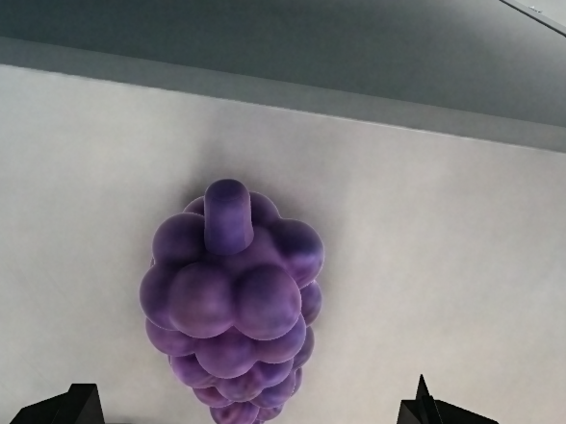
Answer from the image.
Question: Side offset from my fingertips to the spot at (480, 301) (meters)?
Answer: Right by 0.06m

Question: Give the depth of the purple grapes relative to the camera. (Unit: meters)
Answer: 0.11m

Question: how far to the spot at (369, 149) from the fingertips
(Unit: meters)
Answer: 0.07m

Question: What is the depth gap between the gripper fingertips and the spot at (480, 301), along the approach direction only (meters)?
Answer: 0.05m

Question: Is the spot at (471, 62) positioned less than 0.08m from the arm's fingertips? True or false?
Answer: False

